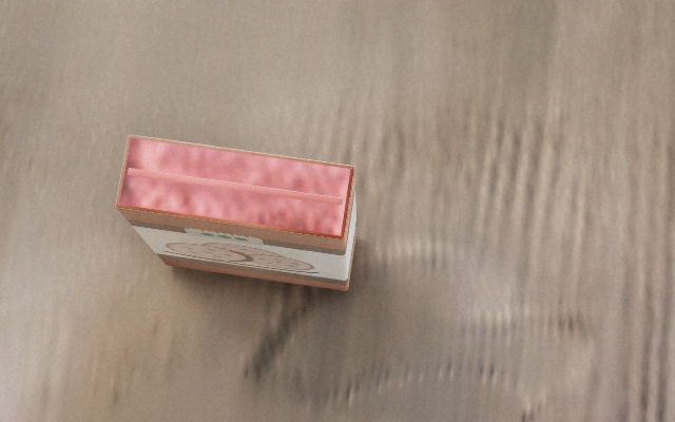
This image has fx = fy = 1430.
pixel 558,245 camera distance (millimetres): 361
pixel 142,370 → pixel 622,169 length (millimetres): 131
measured distance pixel 534,330 to pixel 389,358 (millimetres): 37
sensor-to-pixel 389,358 distance (millimetres): 357
real distance pixel 210,44 to pixel 558,245 (millimetres): 104
pixel 534,330 depth estimate (millimetres): 357
